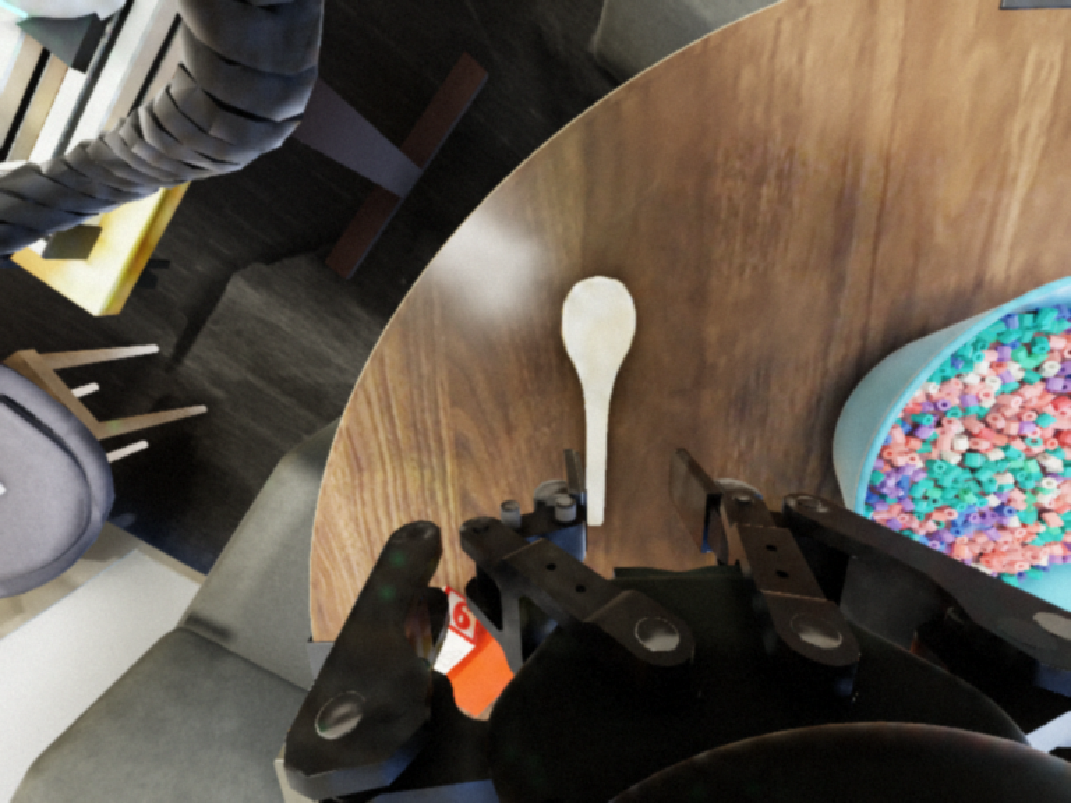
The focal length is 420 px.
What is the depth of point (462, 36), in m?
0.978
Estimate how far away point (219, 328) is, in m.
1.168
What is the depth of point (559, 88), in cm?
100.6
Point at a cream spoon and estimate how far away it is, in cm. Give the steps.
Pixel: (589, 349)
Opposite edges: (598, 276), (598, 525)
Size in pixels = 525 − 276 = 249 px
Physical size ≈ 14.4 cm
Depth = focal length × physical size ÷ size in pixels = 420 × 14.4 ÷ 249 = 24.3 cm
